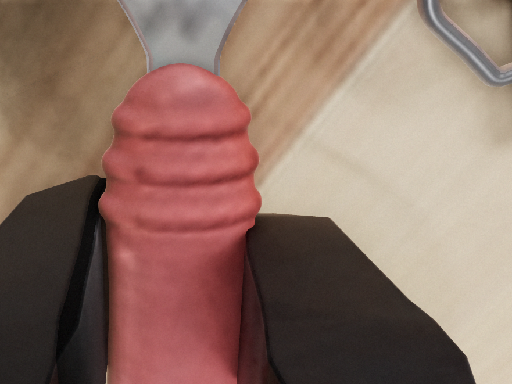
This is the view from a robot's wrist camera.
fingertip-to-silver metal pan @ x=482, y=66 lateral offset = right by 4.6 cm
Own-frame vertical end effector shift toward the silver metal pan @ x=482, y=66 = up
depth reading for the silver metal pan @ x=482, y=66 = 9.7 cm
